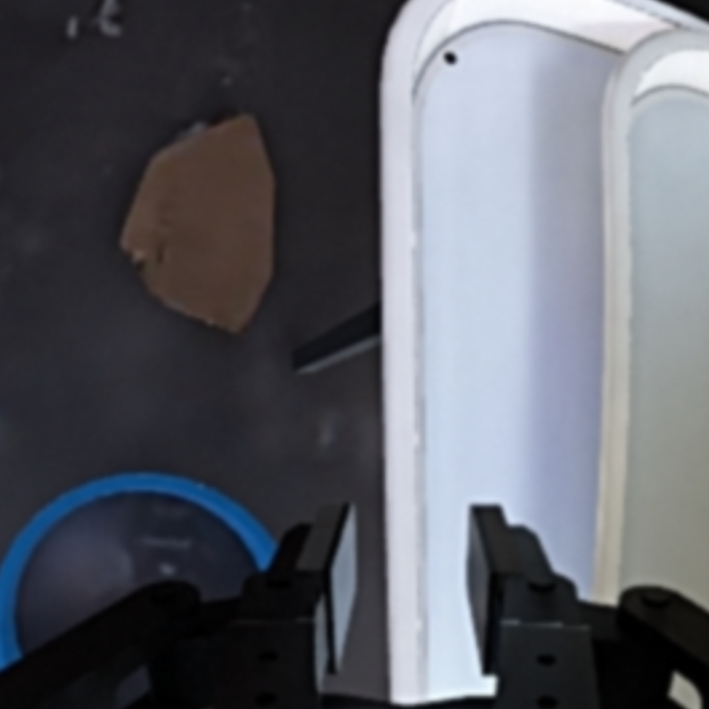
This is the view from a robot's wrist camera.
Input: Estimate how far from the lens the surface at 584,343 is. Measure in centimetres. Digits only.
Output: 24.9
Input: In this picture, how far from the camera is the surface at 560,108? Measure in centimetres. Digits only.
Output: 25.1
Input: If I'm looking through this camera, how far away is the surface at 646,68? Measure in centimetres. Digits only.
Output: 23.3
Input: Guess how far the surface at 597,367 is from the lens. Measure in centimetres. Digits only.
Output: 25.0
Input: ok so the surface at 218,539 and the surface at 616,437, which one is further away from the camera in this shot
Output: surface at 218,539
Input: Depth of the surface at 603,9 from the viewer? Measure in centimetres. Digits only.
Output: 23.9
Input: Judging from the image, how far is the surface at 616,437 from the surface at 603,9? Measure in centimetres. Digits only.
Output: 16.4
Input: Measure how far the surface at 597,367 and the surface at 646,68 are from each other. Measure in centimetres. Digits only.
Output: 11.6
